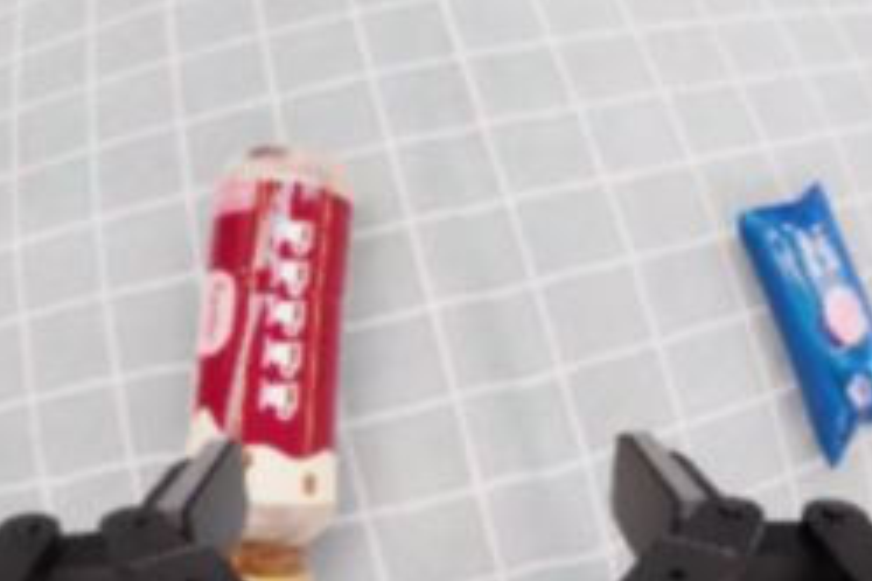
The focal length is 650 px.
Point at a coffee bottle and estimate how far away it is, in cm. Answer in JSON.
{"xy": [278, 348], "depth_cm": 21.3}
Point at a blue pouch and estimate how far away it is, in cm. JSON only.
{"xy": [800, 285], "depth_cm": 24.1}
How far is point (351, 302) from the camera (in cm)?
27.0
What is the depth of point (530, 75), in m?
0.297
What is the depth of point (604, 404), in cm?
25.8
